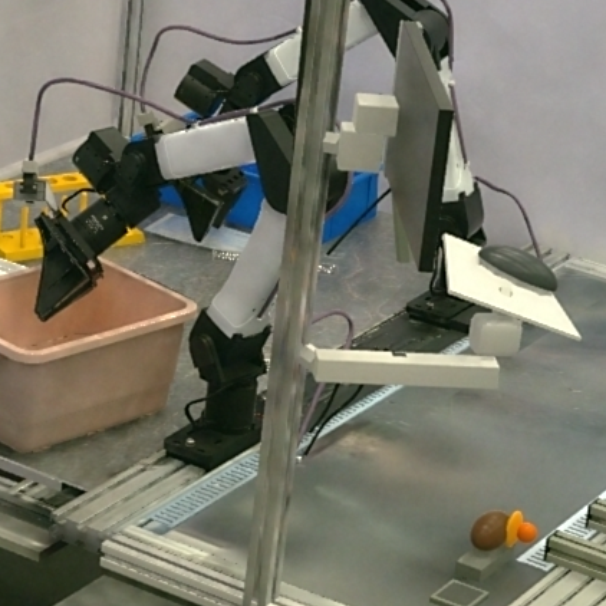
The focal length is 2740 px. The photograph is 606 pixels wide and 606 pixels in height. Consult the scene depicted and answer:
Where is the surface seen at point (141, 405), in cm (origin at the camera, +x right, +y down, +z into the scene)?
(-20.0, 12.7, 339.2)

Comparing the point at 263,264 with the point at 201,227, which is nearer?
the point at 263,264

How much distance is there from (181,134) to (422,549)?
0.580 metres

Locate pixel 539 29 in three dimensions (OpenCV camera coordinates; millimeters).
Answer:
(349, -404, 4047)

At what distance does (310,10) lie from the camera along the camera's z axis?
2.745m

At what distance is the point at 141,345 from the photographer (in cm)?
333.9

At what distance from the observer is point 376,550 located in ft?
10.288

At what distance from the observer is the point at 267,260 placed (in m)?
3.233

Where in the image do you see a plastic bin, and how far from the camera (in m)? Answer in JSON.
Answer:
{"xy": [56, 368], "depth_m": 3.243}

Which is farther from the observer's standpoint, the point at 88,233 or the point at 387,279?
the point at 387,279

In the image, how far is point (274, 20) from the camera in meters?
4.277

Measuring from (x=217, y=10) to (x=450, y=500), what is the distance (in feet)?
4.255

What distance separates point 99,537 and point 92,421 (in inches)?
9.89

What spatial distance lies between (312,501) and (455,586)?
9.98 inches

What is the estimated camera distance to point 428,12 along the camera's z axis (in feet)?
12.387

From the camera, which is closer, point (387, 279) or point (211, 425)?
point (211, 425)

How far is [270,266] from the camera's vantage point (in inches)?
127.31

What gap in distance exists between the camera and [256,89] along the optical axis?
3.837 metres
